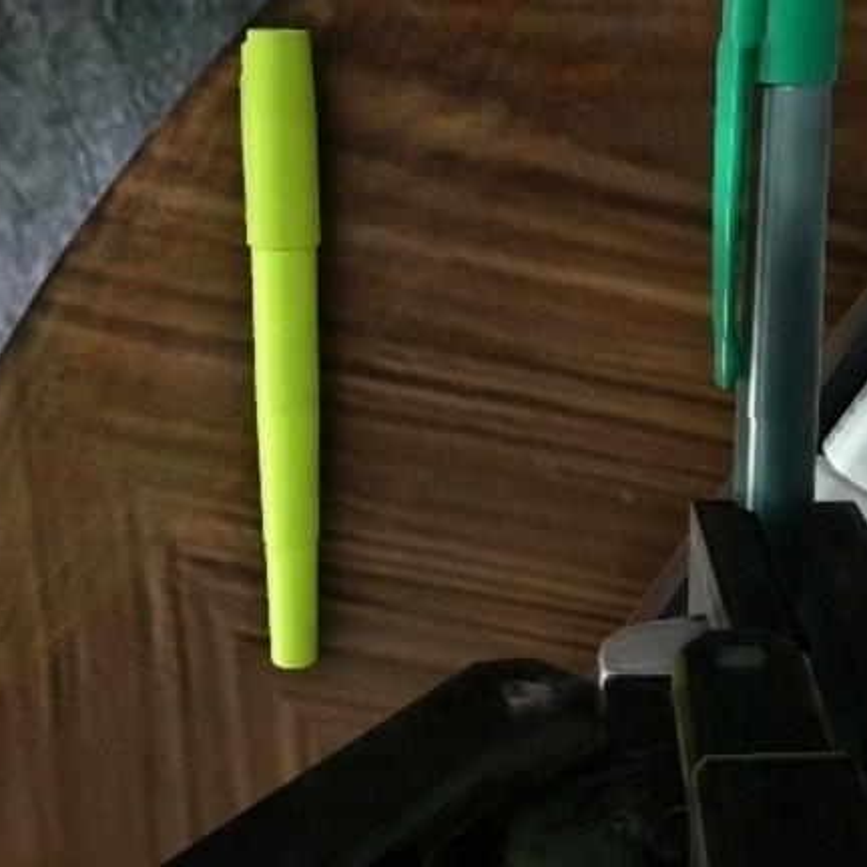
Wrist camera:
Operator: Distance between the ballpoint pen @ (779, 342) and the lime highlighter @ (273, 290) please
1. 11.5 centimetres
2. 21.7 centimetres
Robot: 1
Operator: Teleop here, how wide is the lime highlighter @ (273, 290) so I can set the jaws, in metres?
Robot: 0.010 metres
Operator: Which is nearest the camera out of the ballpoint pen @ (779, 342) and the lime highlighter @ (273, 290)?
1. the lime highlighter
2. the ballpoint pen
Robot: 2
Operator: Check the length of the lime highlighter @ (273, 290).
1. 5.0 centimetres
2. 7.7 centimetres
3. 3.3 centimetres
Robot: 2
